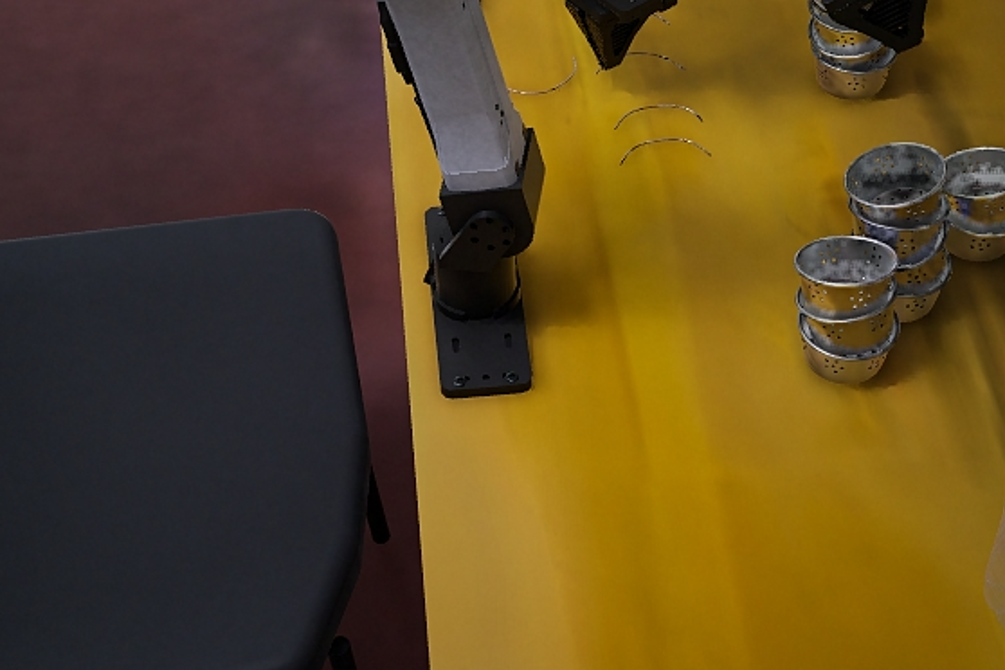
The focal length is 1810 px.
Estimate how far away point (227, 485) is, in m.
1.68
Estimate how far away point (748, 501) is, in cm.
128.0
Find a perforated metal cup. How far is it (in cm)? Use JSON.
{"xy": [906, 186], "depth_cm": 137.0}
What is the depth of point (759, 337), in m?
1.39
